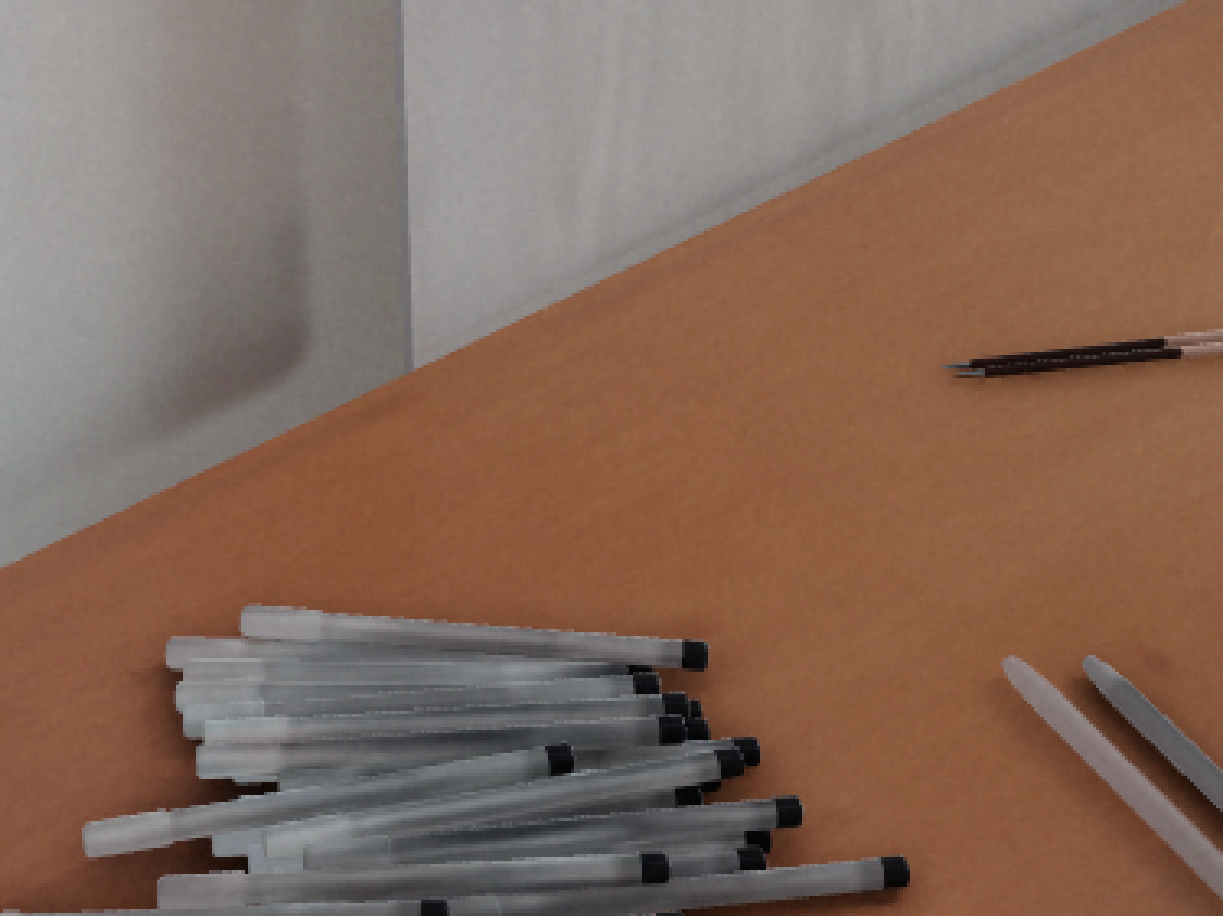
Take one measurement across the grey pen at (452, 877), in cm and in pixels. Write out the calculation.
Actual span ≈ 14.5 cm
Opposite edges: (156, 894), (667, 866)
Span in pixels = √((667 - 156)² + (894 - 866)²) = 512 px
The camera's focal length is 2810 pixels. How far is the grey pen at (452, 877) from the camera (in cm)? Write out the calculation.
Distance from the camera = focal length × actual span / span in pixels = 2810 × 14.5 / 512 = 79.6 cm
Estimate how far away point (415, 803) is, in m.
0.82
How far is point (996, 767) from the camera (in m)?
0.85
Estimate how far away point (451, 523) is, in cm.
94.1
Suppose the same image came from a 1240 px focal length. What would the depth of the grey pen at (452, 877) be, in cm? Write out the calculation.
Distance from the camera = focal length × actual span / span in pixels = 1240 × 14.5 / 512 = 35.1 cm
